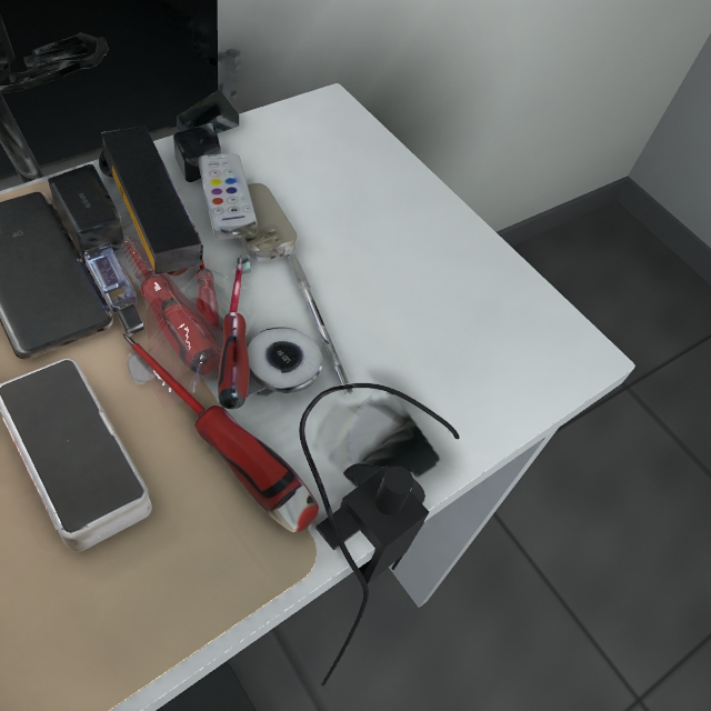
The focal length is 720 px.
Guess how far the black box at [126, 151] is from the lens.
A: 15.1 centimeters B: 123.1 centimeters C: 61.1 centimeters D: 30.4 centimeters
C
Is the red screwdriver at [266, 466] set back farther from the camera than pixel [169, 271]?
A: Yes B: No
B
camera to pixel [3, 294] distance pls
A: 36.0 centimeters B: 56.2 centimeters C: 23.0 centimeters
B
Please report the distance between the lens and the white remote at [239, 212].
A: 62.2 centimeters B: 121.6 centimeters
A
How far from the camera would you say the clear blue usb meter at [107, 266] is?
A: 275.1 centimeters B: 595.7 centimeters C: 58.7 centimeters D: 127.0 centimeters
C
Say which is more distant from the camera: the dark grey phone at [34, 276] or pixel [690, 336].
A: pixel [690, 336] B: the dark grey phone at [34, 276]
A
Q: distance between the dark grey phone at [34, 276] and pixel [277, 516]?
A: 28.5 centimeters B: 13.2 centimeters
A
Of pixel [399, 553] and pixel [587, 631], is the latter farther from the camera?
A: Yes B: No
A
